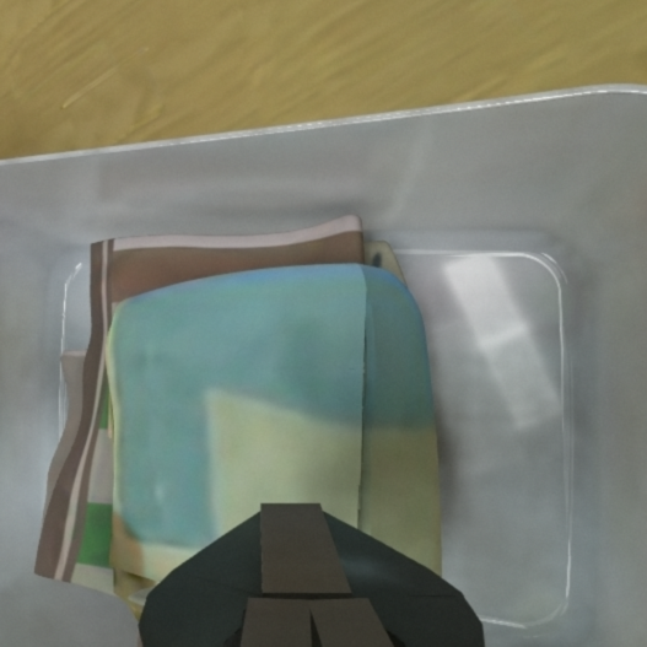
**Would you say the spot at pixel (557,351) is left or right of the gripper?**
right

**What's the left-right and up-down distance between where the gripper is pointing and the spot at pixel (620,219) (mm)? Just the number. Use signs: + is right and down.**
(107, -82)

**Along the tool's pointing axis, how far past the tip is the spot at pixel (557,351) (mm)? Just the number.**
110

**up/down in my cam frame to face the spot at pixel (286,76)**
up

**how much further does the gripper need to advance to be level with the spot at pixel (620,219)
Answer in mm. Just the number.**
57

